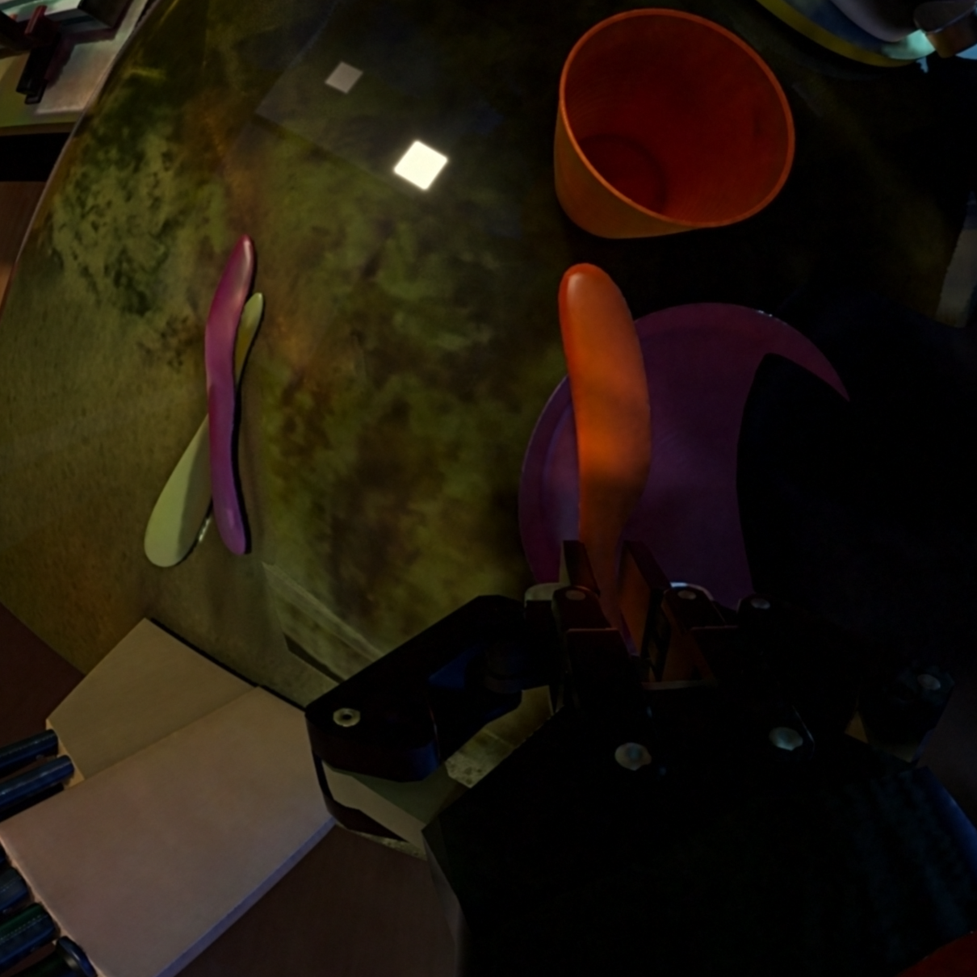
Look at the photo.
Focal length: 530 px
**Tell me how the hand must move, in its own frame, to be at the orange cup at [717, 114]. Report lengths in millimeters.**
50 mm to the right, 166 mm up and 31 mm forward

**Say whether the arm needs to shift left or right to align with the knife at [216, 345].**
Left

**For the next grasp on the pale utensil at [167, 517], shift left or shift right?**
Left

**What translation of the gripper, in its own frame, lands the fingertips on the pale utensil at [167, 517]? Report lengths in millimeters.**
224 mm to the left, 13 mm down and 86 mm forward

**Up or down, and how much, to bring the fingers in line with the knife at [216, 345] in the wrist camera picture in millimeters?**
78 mm up

